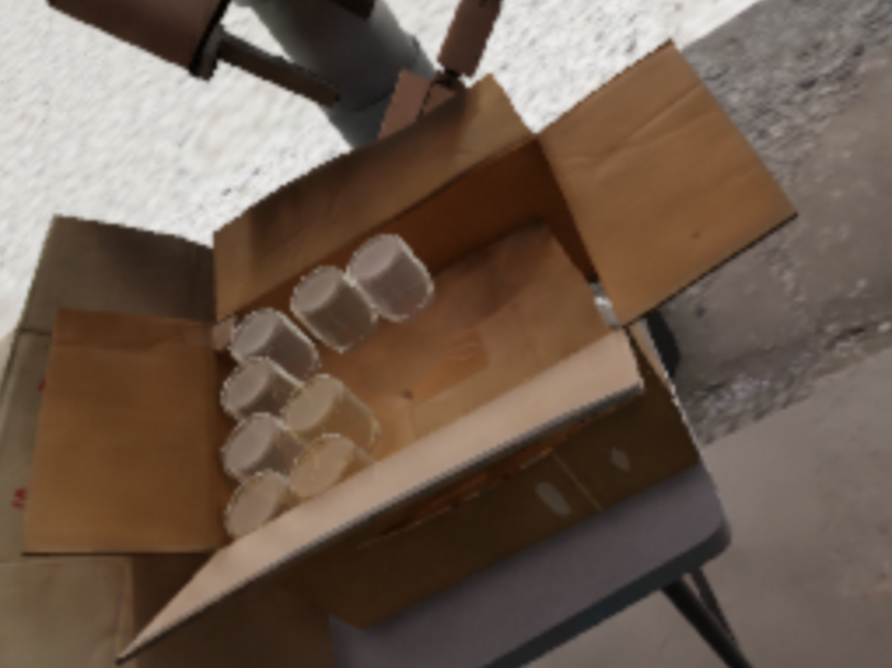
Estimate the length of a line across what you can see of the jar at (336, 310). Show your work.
True size ≈ 8.4 cm
Edge pixels: (304, 278), (368, 342)
Apparent size = √((368 - 304)² + (342 - 278)²) = 91 px
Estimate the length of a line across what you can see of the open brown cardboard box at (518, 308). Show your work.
True size ≈ 56.7 cm
Edge pixels: (59, 555), (769, 174)
Apparent size = √((769 - 59)² + (555 - 174)²) = 806 px
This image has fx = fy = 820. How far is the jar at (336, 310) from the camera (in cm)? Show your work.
Depth = focal length · true size / apparent size = 820 · 8.4 / 91 = 75.7 cm
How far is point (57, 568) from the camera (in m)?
0.683
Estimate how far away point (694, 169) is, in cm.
58.9
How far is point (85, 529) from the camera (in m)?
0.598
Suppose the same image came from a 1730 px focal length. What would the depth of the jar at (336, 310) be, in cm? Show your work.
Depth = focal length · true size / apparent size = 1730 · 8.4 / 91 = 159.7 cm
